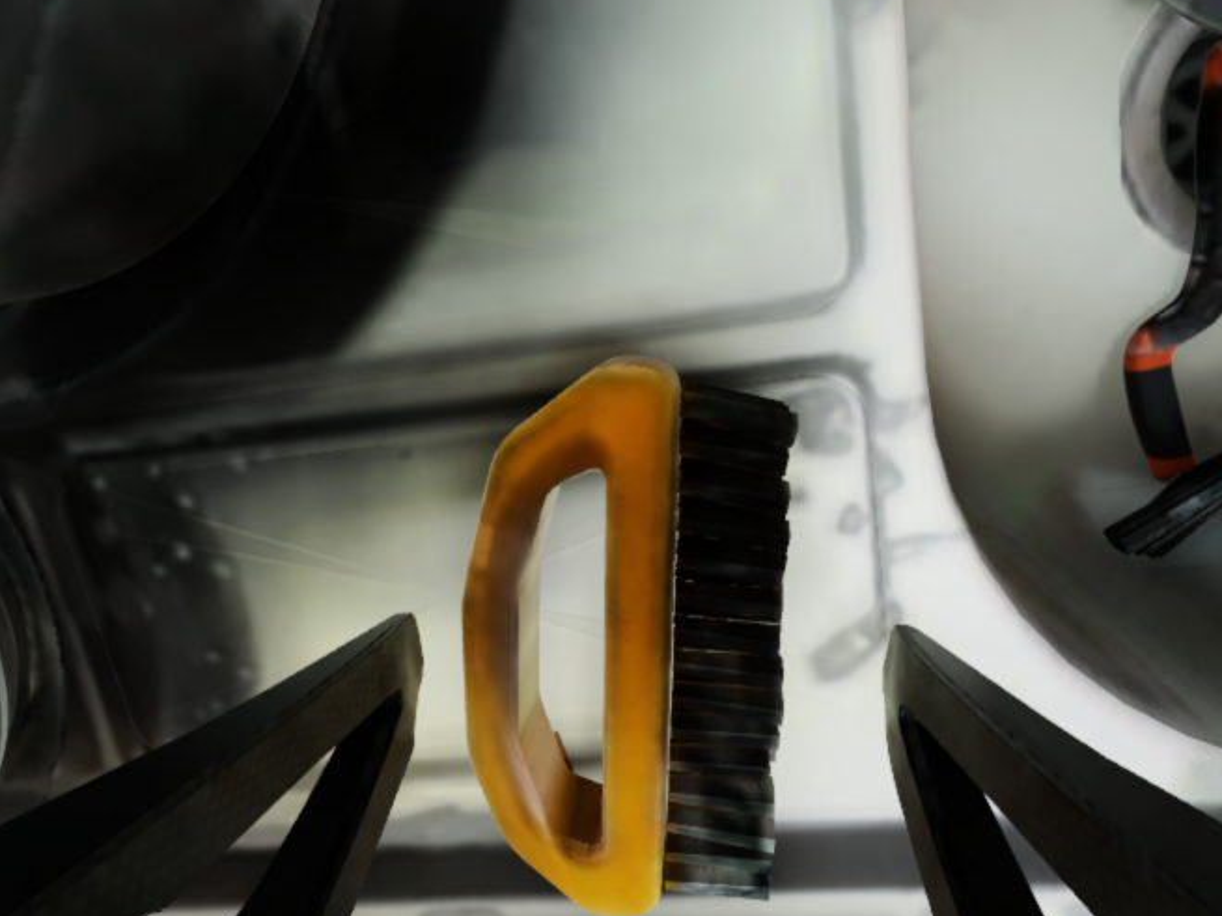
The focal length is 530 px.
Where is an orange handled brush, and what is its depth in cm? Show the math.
Position in the image: (706, 773)
Endpoints: (462, 628), (779, 644)
Size in the image = sqrt((779 - 462)^2 + (644 - 628)^2) = 317 px
Actual size: about 6.1 cm
Depth = focal length * actual size / size in the image = 530 * 6.1 / 317 = 10.2 cm
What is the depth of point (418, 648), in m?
0.10
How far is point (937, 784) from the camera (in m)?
0.08
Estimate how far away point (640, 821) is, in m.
0.11
